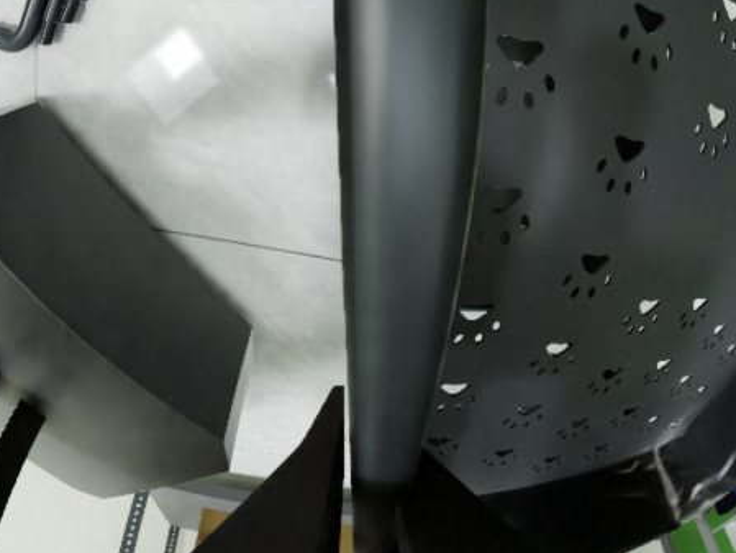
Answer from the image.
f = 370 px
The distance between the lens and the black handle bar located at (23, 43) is 0.265 meters.
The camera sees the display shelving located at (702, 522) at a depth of 0.818 meters.
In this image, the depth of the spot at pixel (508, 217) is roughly 0.117 meters.
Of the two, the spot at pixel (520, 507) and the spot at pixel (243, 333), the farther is the spot at pixel (243, 333).
